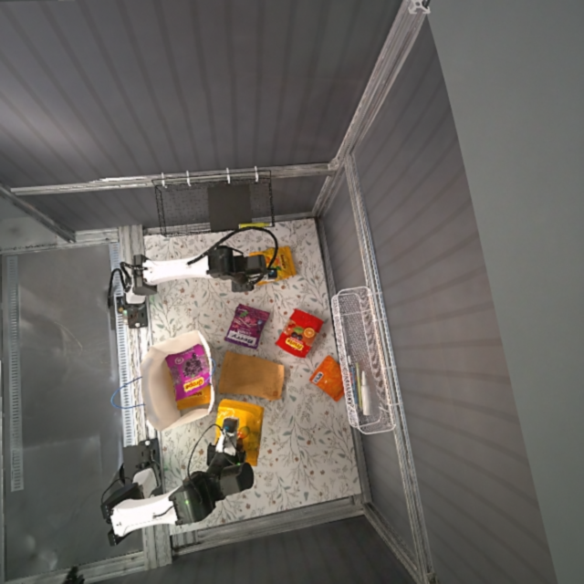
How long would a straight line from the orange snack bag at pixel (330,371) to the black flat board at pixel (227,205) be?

Estimated: 73cm.

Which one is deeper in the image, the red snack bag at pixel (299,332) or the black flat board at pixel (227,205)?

the red snack bag

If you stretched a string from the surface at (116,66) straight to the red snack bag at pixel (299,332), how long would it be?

I get 98cm.

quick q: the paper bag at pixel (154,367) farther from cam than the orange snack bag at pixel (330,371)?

No.

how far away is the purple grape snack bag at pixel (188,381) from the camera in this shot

Looks like 122cm.

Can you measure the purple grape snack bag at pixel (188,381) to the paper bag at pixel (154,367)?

I'd say 13cm.

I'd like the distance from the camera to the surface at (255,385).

I'd say 134cm.

